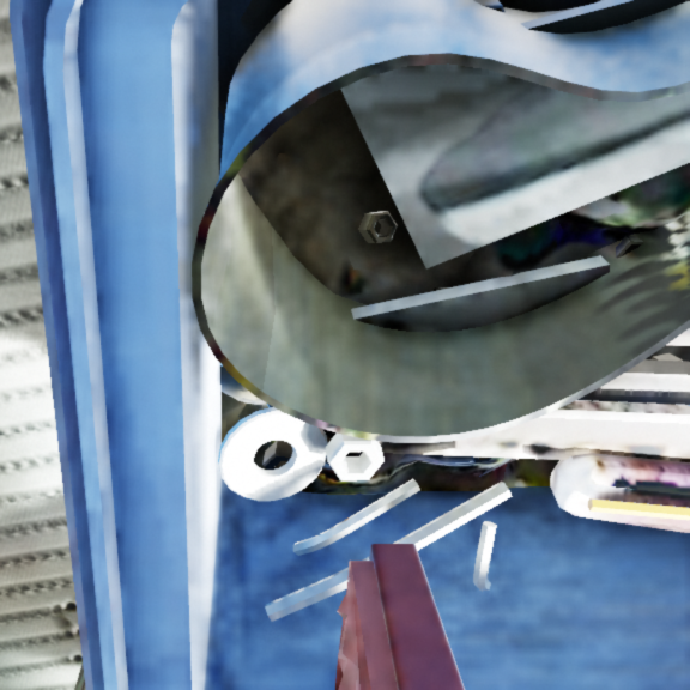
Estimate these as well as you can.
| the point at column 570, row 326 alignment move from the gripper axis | right by 2.9 inches; down by 0.5 inches |
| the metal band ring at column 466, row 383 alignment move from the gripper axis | right by 2.1 inches; down by 0.7 inches |
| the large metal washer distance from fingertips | 4.3 inches |
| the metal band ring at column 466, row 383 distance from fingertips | 3.7 inches |
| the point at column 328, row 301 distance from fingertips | 4.0 inches |
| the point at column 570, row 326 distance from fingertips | 4.5 inches |
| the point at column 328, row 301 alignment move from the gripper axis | right by 1.3 inches; down by 0.5 inches |
